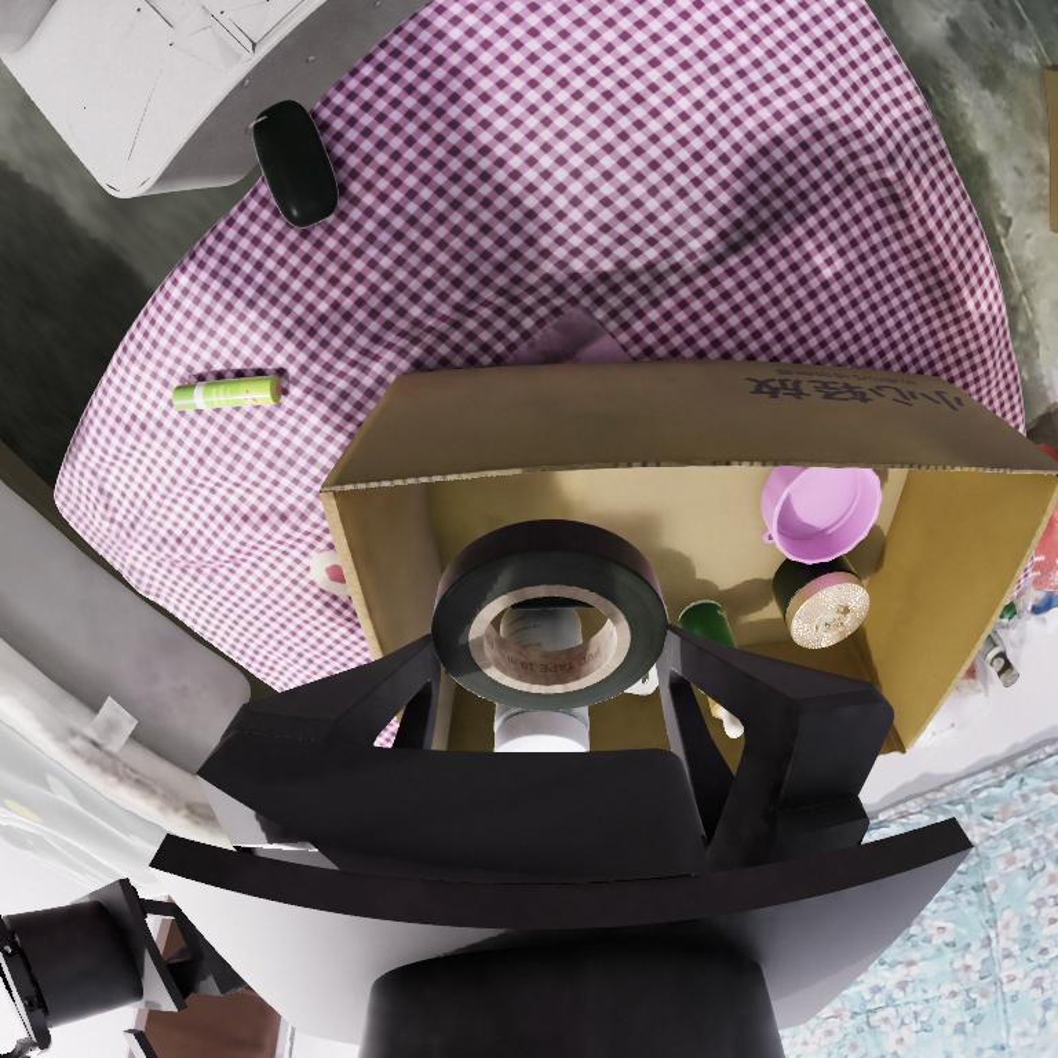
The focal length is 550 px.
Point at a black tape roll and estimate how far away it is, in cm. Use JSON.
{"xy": [510, 671], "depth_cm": 15.2}
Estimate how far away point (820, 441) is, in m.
0.167
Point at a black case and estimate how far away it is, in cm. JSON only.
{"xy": [276, 149], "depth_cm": 17.3}
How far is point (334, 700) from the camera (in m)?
0.084
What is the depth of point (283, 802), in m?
0.062
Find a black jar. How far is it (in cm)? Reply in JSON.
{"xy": [794, 571], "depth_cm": 29.8}
